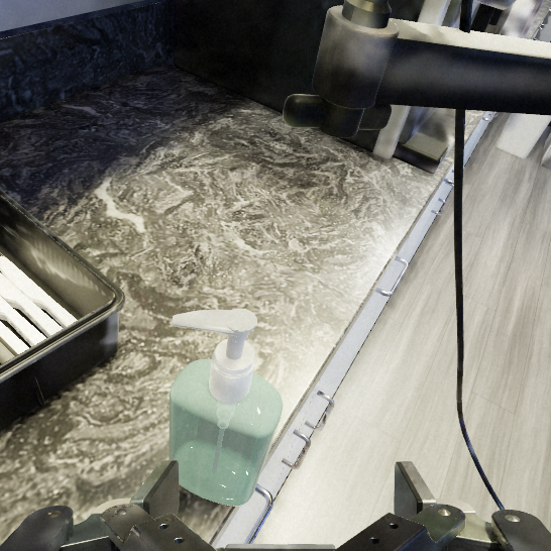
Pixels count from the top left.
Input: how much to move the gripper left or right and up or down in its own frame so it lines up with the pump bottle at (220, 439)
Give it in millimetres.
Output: Left 46 millimetres, down 20 millimetres.
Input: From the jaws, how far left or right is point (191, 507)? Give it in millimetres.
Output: Left 82 millimetres.
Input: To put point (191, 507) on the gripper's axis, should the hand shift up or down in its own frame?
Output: Down.
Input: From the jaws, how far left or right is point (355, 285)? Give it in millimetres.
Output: Right 77 millimetres.
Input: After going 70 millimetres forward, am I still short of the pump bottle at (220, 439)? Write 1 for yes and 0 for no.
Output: 1
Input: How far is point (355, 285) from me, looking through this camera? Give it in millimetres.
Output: 597 millimetres.
